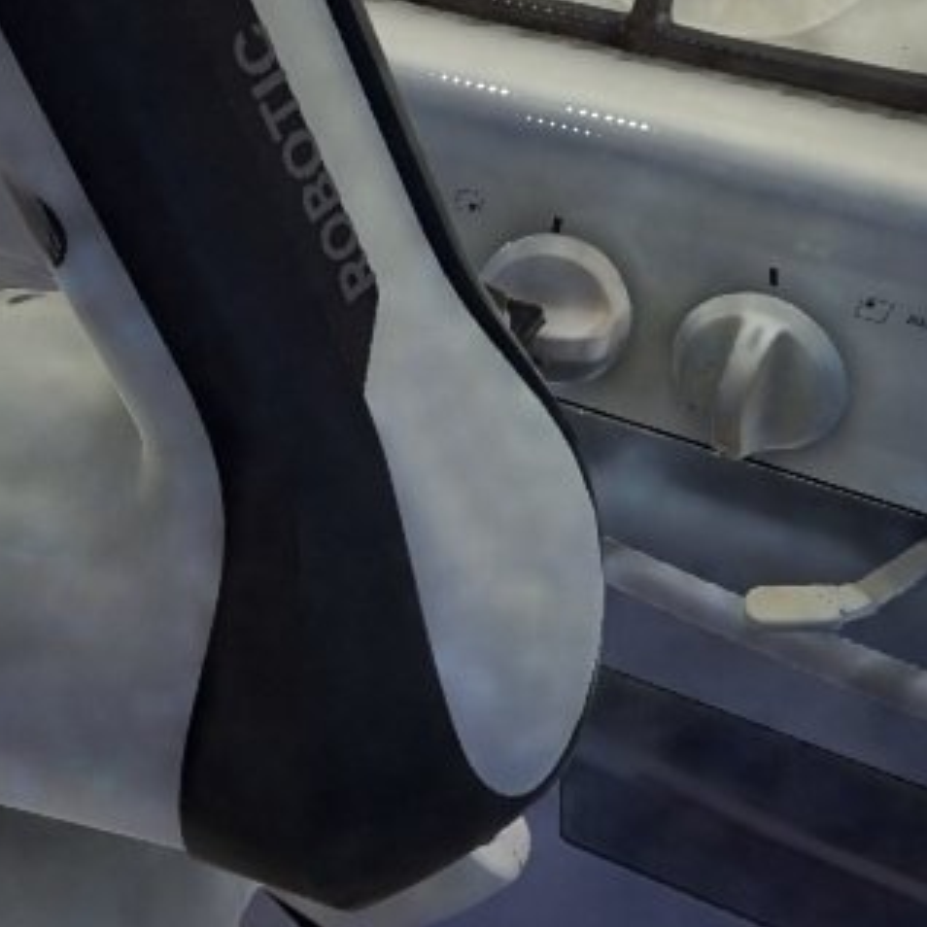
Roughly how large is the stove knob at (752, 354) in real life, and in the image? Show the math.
Physical size ≈ 5.5 cm
Edges: (733, 295), (784, 448)
Apparent size = √((784 - 733)² + (448 - 295)²) = 161 px
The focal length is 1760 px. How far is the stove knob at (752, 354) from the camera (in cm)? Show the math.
Depth = focal length · physical size / apparent size = 1760 · 5.5 / 161 = 60.1 cm
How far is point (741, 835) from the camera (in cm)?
75.1
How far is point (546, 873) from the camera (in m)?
0.848
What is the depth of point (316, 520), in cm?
24.3
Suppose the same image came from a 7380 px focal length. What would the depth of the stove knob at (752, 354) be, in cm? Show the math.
Depth = focal length · physical size / apparent size = 7380 · 5.5 / 161 = 252.1 cm
